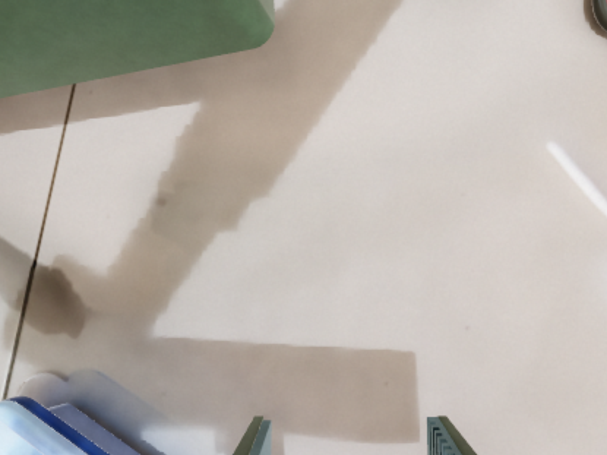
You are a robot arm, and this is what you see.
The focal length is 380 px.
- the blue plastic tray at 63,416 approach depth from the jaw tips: 94mm.
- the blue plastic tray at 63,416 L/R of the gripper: Left.
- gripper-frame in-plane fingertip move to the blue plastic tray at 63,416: 165mm left; 28mm down.
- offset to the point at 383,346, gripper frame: 21mm right; 20mm up; 67mm forward.
